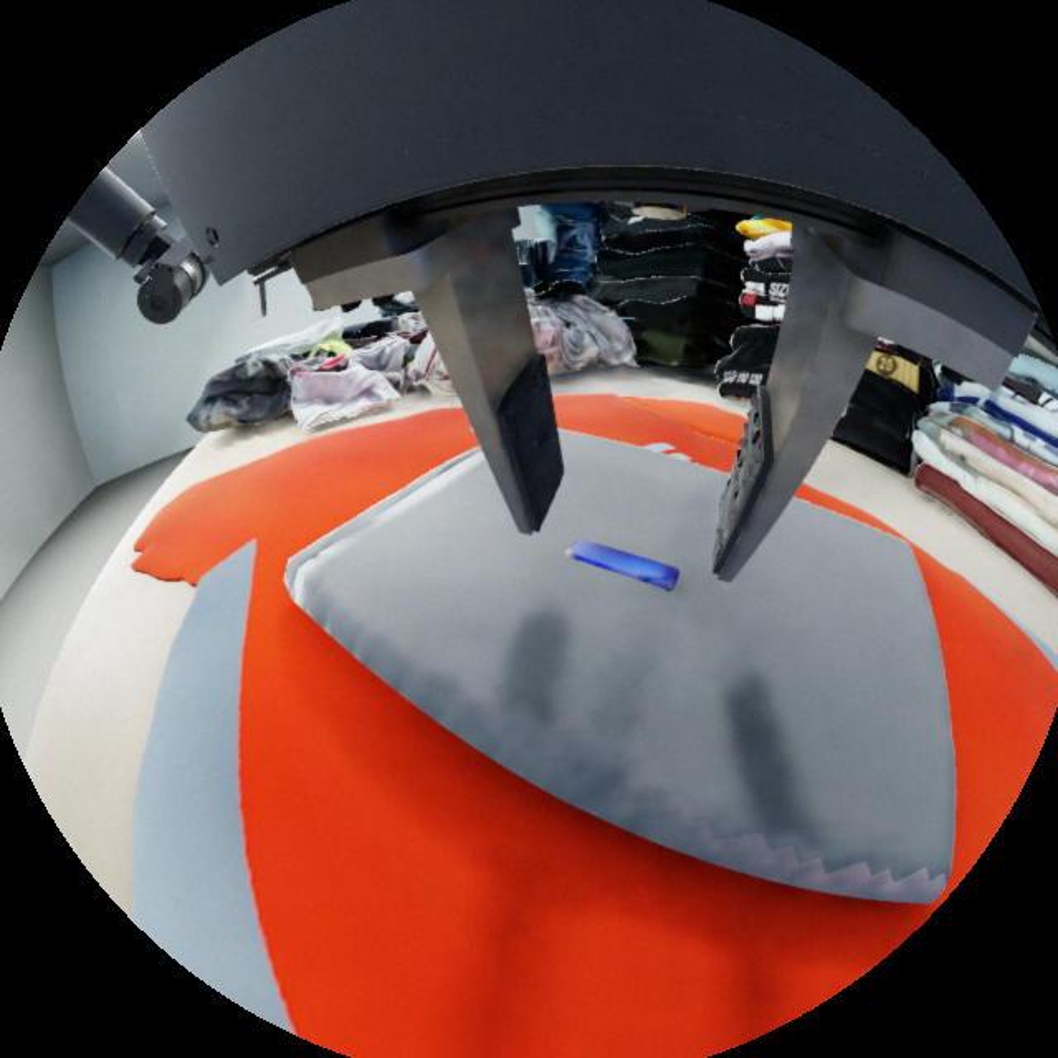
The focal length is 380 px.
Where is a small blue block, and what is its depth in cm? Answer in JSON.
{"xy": [653, 576], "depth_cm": 11.7}
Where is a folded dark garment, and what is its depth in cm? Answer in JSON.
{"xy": [645, 290], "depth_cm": 51.4}
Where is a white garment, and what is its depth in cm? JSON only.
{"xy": [314, 379], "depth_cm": 38.5}
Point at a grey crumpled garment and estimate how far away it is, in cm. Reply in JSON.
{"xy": [262, 395], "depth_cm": 38.8}
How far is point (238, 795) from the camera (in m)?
0.07
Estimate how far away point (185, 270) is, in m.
0.23
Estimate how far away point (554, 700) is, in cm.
8.0
